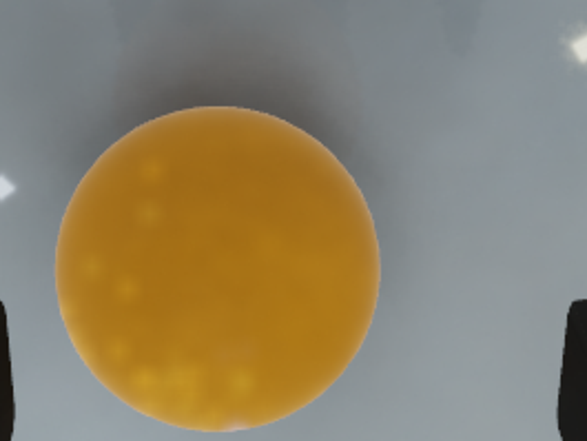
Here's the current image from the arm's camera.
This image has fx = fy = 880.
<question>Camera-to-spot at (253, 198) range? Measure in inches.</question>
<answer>roughly 3.7 inches</answer>
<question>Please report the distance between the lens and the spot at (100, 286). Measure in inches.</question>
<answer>roughly 3.7 inches</answer>
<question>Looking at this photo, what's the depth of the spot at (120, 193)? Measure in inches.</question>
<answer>roughly 3.8 inches</answer>
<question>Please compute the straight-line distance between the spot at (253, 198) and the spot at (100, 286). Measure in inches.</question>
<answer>roughly 0.8 inches</answer>
